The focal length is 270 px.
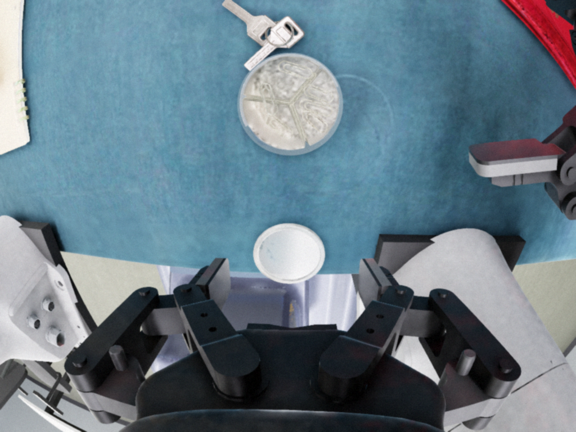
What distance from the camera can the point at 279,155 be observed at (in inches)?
7.27

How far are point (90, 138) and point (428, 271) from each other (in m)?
0.299

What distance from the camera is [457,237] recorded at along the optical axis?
7.61 inches

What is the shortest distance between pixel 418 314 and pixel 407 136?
0.129 meters

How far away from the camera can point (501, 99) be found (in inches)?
6.04

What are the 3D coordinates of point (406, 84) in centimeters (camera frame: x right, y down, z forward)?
(8.2, -9.1, 15.8)

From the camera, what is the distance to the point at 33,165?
0.187 m

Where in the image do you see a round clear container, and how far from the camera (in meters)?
(241, 116), 0.146 meters

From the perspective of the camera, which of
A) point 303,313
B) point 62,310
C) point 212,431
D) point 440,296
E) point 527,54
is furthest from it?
point 303,313

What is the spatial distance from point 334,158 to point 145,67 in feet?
0.506

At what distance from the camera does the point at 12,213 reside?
0.215 m

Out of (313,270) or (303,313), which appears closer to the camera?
(313,270)

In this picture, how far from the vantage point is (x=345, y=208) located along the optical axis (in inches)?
7.96

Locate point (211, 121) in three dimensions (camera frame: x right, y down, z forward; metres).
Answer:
(-0.054, -0.066, 0.174)

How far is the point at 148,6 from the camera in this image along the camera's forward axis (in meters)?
0.133

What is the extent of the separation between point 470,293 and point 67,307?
41.6 centimetres

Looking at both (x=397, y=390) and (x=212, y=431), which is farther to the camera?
(x=397, y=390)

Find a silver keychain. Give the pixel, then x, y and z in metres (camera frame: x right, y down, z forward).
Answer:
(257, 31), at (-0.020, -0.118, 0.142)

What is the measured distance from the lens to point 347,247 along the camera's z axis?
0.218 meters
